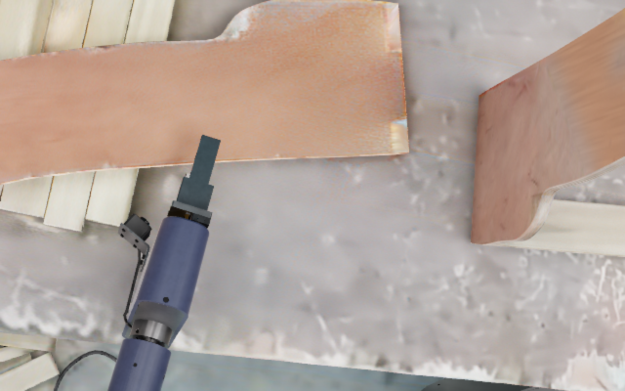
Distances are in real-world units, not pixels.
Measured point to point, pixel [294, 232] and pixel [519, 54] are 32.7 cm apart.
Pixel [562, 108] has a depth from the camera of 91.0 cm.
Checking pixel [399, 382] against pixel [519, 54], the one with less depth is pixel [519, 54].
In this photo, of pixel [170, 307] and pixel [294, 232], the one closer to the camera is pixel [170, 307].
The distance between the lens and pixel [227, 4] is 111.5 cm.
The distance between the lens and pixel [220, 98] is 106.3 cm.
The Euclidean distance from pixel [170, 307] to pixel [562, 108] measures 38.7 cm.
